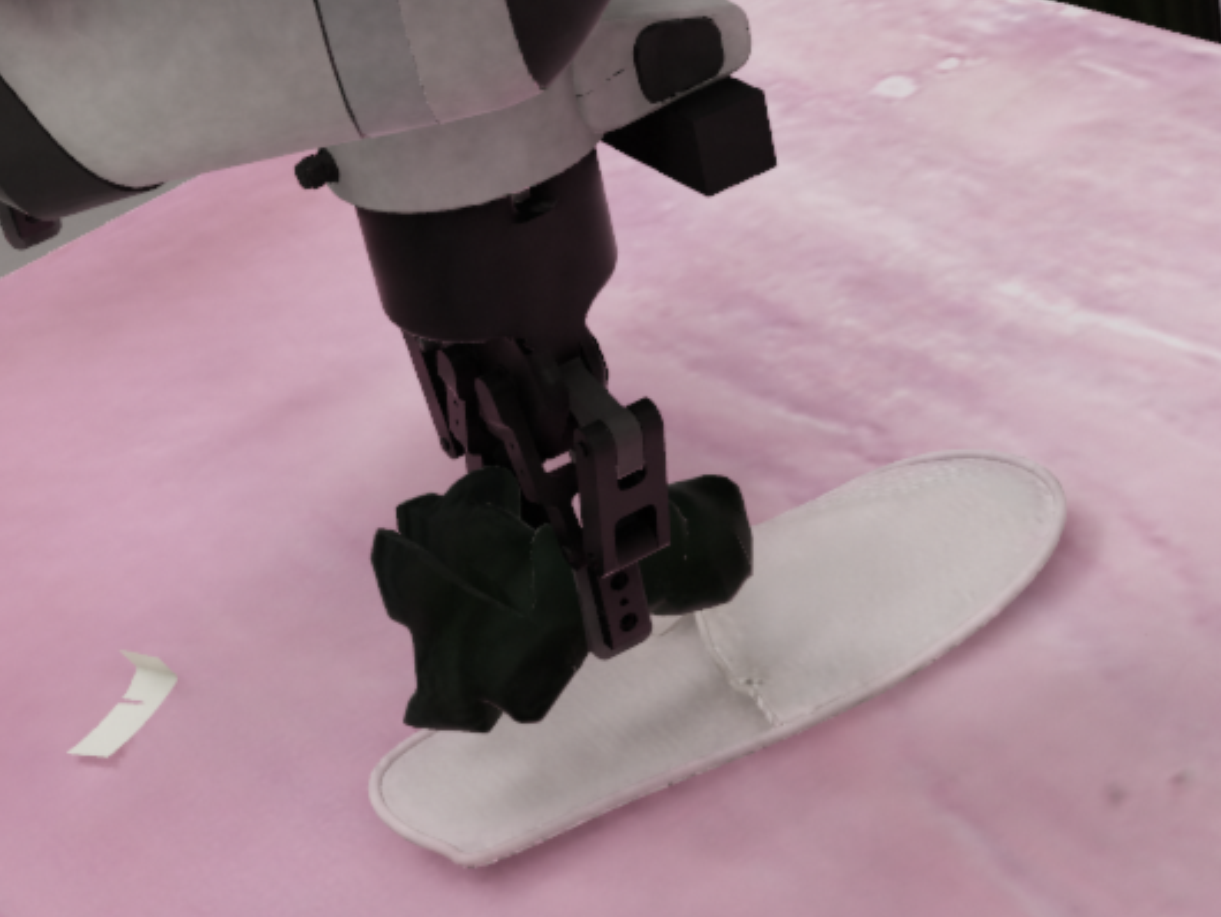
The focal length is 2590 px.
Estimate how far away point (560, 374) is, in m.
0.775
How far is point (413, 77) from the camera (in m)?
0.629
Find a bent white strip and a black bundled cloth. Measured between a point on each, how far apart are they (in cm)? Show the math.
Bent white strip: at (127, 720), depth ~ 98.9 cm
Black bundled cloth: at (478, 646), depth ~ 82.7 cm
Difference in the image plane ~ 13.5 cm
Depth difference = 98.9 - 82.7 = 16.2 cm
Distance = sqrt(difference in the image plane**2 + depth difference**2) = sqrt(13.5**2 + 16.2**2) = 21.1 cm
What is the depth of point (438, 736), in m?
0.913
